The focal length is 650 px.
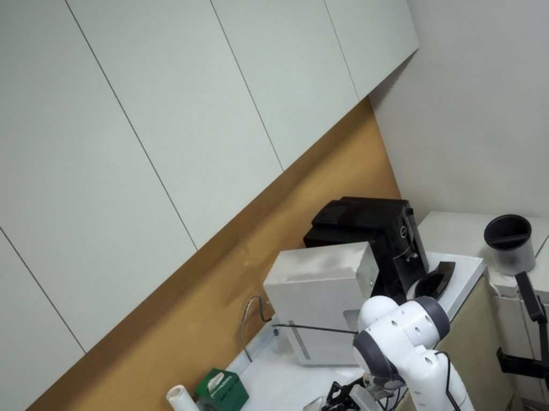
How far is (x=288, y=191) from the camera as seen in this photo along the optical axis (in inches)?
99.91

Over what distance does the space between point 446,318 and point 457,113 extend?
146.5 cm

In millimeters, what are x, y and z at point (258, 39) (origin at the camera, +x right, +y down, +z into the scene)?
(-49, -495, 1940)

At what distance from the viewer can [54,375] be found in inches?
59.95

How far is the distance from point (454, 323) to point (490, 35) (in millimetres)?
1051

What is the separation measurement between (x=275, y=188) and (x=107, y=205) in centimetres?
97.6

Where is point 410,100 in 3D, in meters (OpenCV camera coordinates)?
(0.575, -0.444, 2.760)

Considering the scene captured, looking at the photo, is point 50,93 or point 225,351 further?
point 225,351

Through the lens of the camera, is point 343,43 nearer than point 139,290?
No

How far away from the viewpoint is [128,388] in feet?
6.735

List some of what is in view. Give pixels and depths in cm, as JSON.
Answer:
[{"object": "silver knock box", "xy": [512, 266], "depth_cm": 243.1}, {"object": "white paper towel roll", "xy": [175, 398], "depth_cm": 203.5}]

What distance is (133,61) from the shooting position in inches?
64.37

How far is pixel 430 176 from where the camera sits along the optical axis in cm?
293.9

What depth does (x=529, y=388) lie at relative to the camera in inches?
105.71

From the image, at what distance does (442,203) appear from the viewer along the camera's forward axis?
2.986 metres

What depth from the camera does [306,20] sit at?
6.857ft

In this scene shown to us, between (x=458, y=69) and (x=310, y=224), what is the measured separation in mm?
837

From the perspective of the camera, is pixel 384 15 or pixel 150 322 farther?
pixel 384 15
